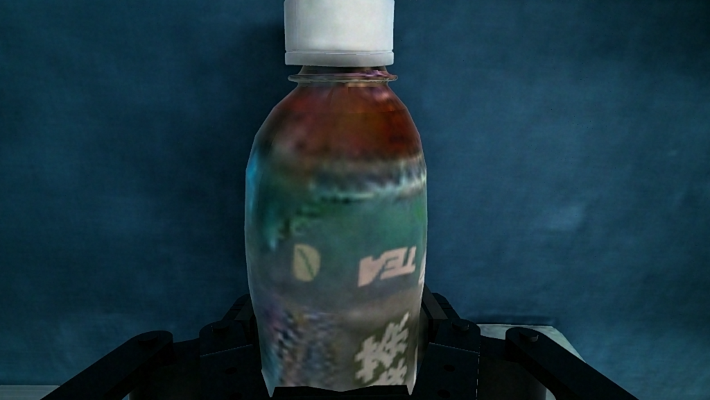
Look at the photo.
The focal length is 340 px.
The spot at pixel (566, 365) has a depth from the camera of 8.6 centimeters.
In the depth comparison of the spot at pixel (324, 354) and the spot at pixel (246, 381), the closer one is the spot at pixel (246, 381).
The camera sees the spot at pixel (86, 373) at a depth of 8.1 centimeters.
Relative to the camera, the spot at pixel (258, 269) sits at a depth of 9.8 centimeters.
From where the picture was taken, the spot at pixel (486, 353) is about 9.9 centimeters away.
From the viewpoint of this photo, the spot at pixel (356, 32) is 8.4 centimeters away.
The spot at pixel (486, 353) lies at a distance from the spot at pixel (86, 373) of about 10.4 centimeters.
